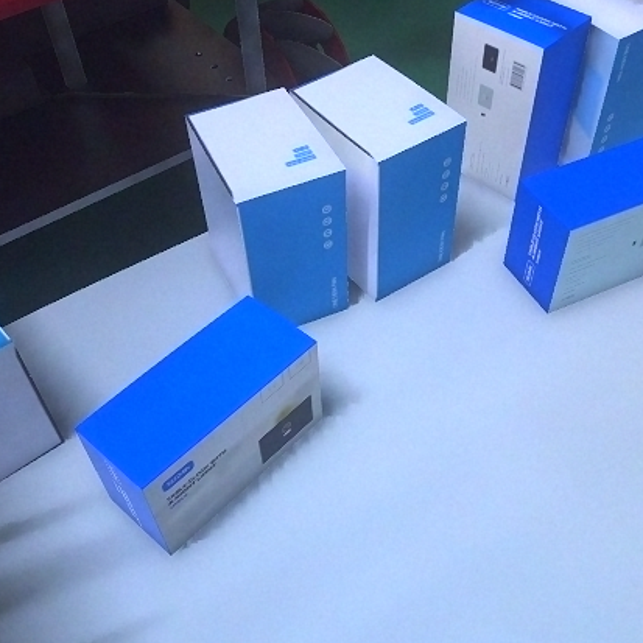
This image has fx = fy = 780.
(1) What's the spatial distance between the white topped box at (284, 259) and the surface at (446, 346) (cm)? Format: JSON
Solution: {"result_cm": 16.0}
(2) What's the depth to the white topped box at (284, 259) (cm)? Format: JSON
Solution: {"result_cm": 63.1}
(3) How far from the surface at (492, 288) is the surface at (383, 486) (cm)? Format: JSON
Solution: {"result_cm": 23.2}
